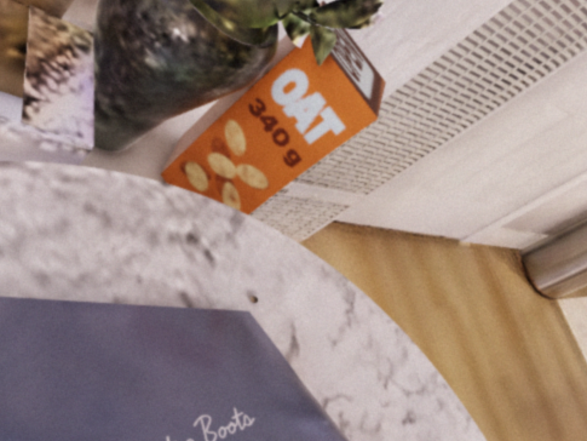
[request] Say whether the potted plant @ (180, 3) is located less than 380 mm from the camera that shot this. Return JSON.
[reply] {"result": false}
[request] What depth would a depth sensor at the camera report for the spot at pixel (529, 7) (mm)? Return JSON.
[reply] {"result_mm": 1176}
[request] which is nearer, the spot at pixel (453, 377) or the spot at pixel (232, 402)
Return JSON.
[reply] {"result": "spot at pixel (232, 402)"}
[request] Which one is less deep in the scene, the spot at pixel (18, 162) or the spot at pixel (72, 404)? Return JSON.
[reply] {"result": "spot at pixel (72, 404)"}
[request] Which sits further from the lens, the spot at pixel (507, 121) or the spot at pixel (209, 425)? Return JSON.
[reply] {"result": "spot at pixel (507, 121)"}
[request] In three-dimensional space, how far apart are the spot at pixel (507, 121) and the spot at pixel (453, 377) (mm)? Return JSON.
[reply] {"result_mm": 923}
[request] What's the spatial distance between the spot at pixel (232, 402) and the potted plant @ (180, 3) (mm)? Return JSON.
[reply] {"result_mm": 373}
